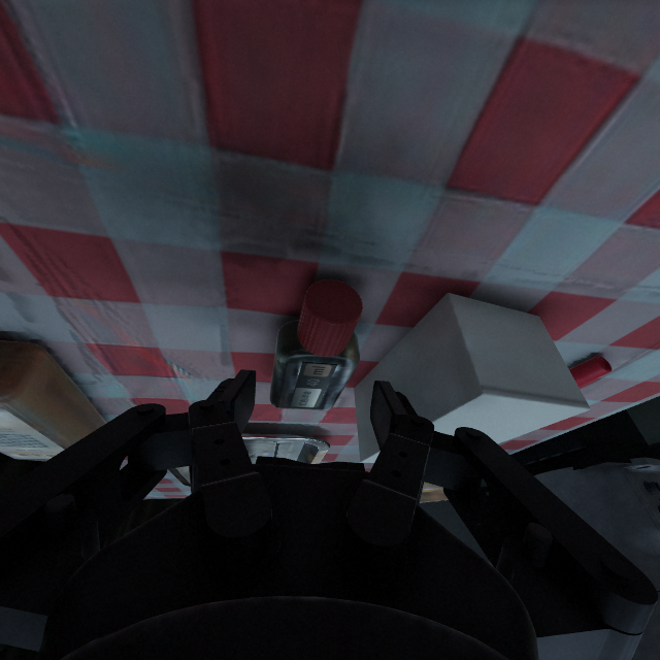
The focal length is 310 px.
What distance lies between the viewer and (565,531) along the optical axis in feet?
0.229

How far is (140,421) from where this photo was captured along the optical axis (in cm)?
9.6

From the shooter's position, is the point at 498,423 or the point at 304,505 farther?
the point at 498,423

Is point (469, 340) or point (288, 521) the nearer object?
point (288, 521)

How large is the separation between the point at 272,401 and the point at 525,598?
0.157 meters

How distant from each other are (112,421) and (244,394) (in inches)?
1.91

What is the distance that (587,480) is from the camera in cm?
43.1

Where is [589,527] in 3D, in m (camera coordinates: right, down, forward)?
(0.061, 0.046, 0.072)

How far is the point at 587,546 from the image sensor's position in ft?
0.218

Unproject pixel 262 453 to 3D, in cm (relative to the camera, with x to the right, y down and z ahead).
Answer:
(-8.4, 15.3, 37.9)

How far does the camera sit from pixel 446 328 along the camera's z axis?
14.9cm

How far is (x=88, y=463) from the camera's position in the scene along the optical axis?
0.076 m

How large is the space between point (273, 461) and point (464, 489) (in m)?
0.068

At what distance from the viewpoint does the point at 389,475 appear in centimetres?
7.5

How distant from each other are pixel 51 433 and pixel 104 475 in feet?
0.565

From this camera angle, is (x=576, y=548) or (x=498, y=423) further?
(x=498, y=423)

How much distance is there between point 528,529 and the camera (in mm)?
70
